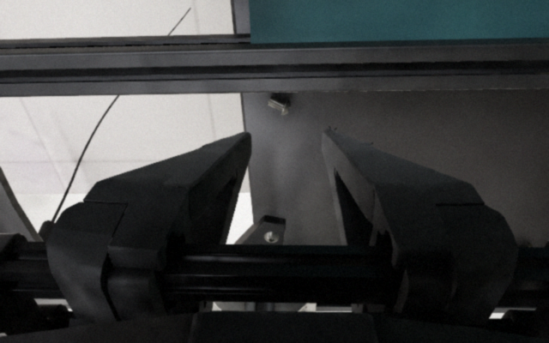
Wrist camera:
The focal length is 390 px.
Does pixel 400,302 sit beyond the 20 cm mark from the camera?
no
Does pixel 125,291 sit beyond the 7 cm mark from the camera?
yes
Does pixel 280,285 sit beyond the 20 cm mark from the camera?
no
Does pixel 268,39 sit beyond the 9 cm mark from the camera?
yes
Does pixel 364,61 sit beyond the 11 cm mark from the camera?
yes
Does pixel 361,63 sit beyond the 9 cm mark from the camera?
yes
